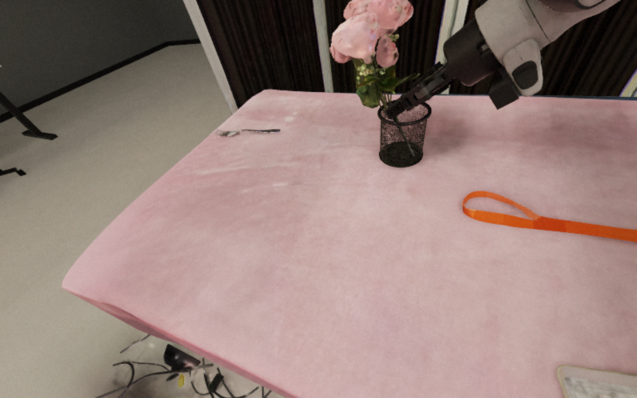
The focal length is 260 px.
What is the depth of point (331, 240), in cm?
40.5
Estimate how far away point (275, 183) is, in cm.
52.7
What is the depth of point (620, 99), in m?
0.522
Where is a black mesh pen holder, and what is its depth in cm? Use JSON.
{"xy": [401, 160], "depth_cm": 50.8}
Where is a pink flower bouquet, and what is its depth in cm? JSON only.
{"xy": [360, 37], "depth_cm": 35.2}
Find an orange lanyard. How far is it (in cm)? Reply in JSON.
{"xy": [612, 232], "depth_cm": 33.8}
